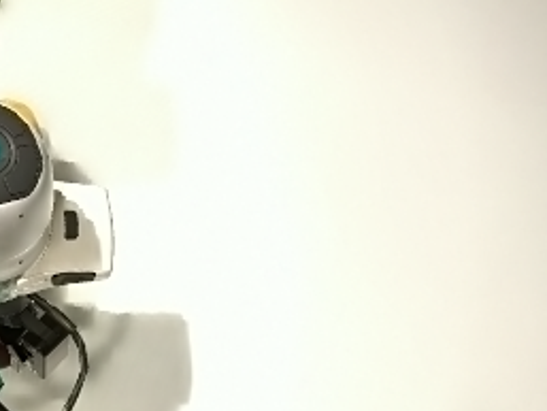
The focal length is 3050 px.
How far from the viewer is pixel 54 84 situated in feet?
7.742

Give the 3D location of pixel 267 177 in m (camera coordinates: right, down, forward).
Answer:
(-0.005, -0.021, 2.341)

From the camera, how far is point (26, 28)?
2.376 m

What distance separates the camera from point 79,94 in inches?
92.82

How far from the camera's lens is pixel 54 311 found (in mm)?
2084

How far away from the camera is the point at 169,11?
2389 mm

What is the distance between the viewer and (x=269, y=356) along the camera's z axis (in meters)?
2.286

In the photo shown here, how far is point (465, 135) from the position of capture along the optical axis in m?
2.365

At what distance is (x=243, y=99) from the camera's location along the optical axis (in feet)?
7.759

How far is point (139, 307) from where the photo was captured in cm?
229.5
